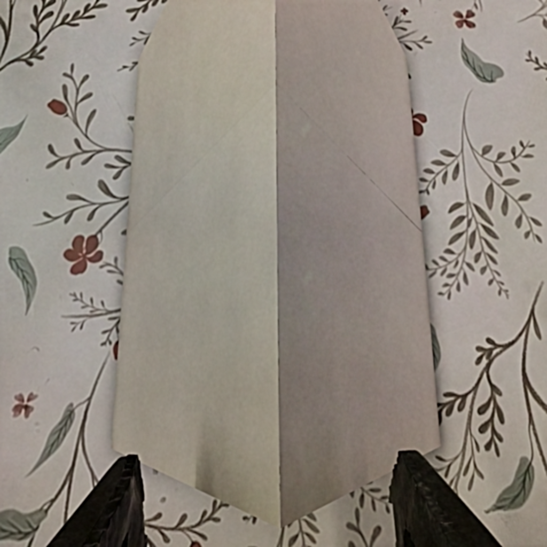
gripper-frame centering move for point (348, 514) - 3 centimeters to the right and 9 centimeters down.
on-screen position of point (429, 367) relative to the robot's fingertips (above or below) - Above.
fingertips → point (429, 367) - 12 centimeters.
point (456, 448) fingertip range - 13 centimeters.
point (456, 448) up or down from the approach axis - Down.
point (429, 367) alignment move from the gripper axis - 7 centimeters to the right and 5 centimeters down.
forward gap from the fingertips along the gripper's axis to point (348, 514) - 5 centimeters.
